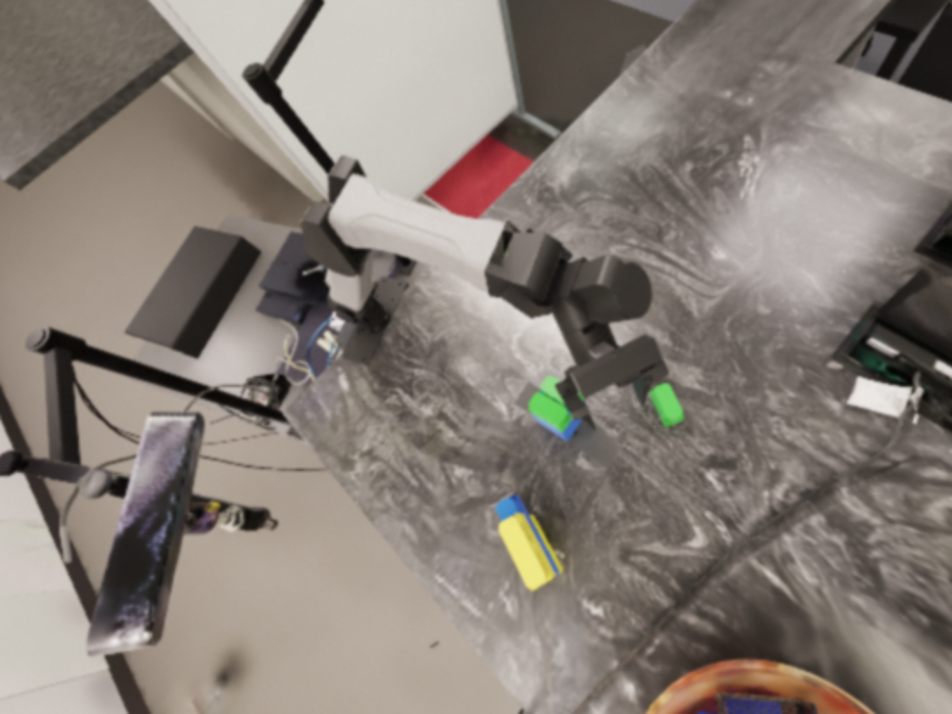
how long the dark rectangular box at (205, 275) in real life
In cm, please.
37.9

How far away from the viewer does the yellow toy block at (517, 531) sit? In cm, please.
55.9

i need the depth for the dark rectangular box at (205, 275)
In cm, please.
121.9

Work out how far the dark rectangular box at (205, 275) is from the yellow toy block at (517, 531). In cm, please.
125.3

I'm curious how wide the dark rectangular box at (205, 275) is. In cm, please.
22.0

